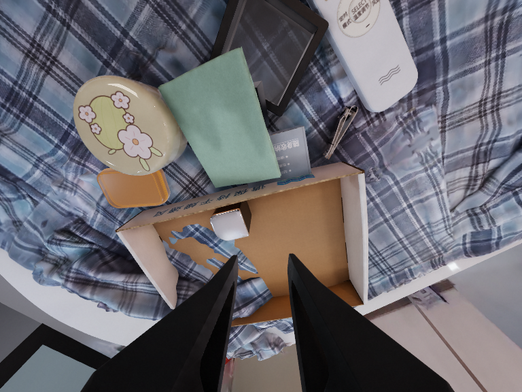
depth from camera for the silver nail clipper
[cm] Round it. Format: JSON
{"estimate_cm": 17}
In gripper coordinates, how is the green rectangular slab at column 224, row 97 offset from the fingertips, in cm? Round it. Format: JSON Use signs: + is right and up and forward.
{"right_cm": -3, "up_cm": 10, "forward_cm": 6}
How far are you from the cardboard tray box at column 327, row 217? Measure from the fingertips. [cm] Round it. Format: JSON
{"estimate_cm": 13}
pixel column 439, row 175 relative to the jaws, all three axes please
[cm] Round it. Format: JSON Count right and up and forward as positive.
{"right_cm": 19, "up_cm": 3, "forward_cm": 11}
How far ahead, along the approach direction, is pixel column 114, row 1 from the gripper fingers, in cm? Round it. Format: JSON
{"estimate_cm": 10}
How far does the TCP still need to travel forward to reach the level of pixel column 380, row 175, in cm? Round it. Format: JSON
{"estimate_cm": 11}
